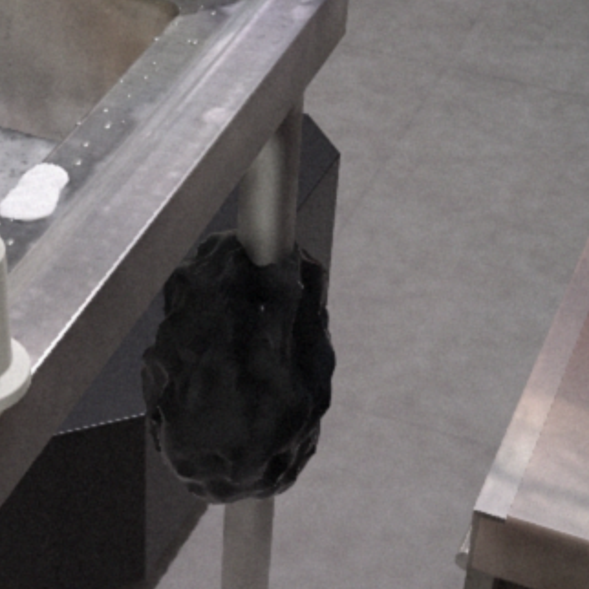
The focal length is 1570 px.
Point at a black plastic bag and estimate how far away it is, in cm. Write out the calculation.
Pixel: (229, 328)
Endpoints: (145, 349), (330, 389)
Size in pixels = √((330 − 145)² + (389 − 349)²) = 189 px
Real size ≈ 12.8 cm
Depth = focal length × real size / size in pixels = 1570 × 12.8 / 189 = 106.3 cm
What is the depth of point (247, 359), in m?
1.028
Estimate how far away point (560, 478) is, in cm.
46.0
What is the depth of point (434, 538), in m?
1.598
